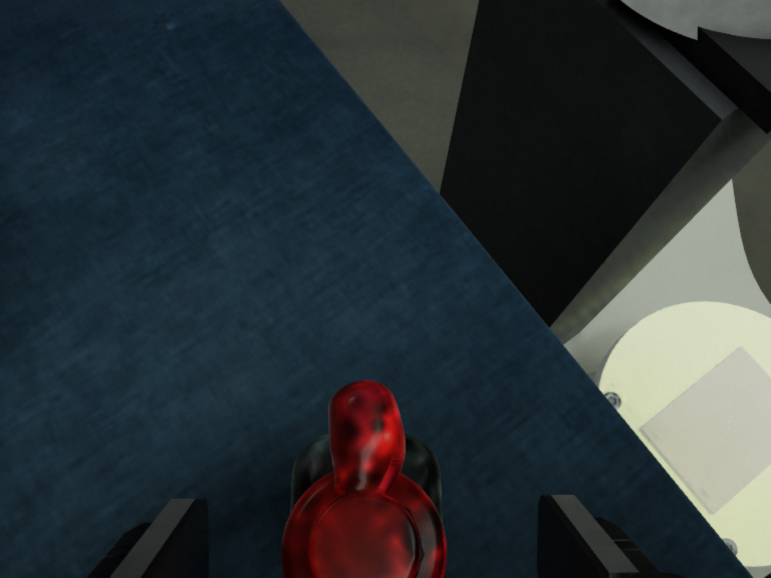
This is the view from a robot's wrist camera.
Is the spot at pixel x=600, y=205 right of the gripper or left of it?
Right
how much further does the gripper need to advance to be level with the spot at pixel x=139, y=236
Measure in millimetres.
99 millimetres
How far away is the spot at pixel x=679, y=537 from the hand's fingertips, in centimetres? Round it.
11 centimetres
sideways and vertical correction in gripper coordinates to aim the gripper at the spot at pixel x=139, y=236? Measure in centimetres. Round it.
8 centimetres left, 7 centimetres up
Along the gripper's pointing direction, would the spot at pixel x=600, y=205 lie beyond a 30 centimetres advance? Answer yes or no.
No
